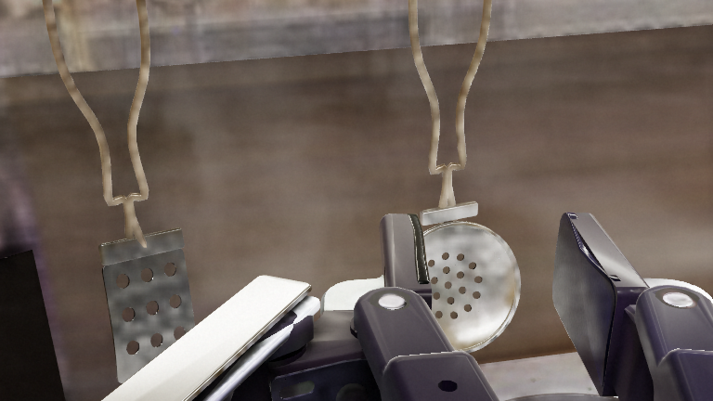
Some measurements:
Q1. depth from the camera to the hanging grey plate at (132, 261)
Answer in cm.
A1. Depth: 23.7 centimetres.

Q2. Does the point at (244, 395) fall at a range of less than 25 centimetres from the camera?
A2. yes

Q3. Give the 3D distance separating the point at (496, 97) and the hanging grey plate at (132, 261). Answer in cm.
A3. About 14.5 centimetres, straight-line.

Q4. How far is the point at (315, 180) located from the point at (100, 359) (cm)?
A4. My estimate is 11.2 centimetres.

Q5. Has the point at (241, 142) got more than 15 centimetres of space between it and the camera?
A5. yes

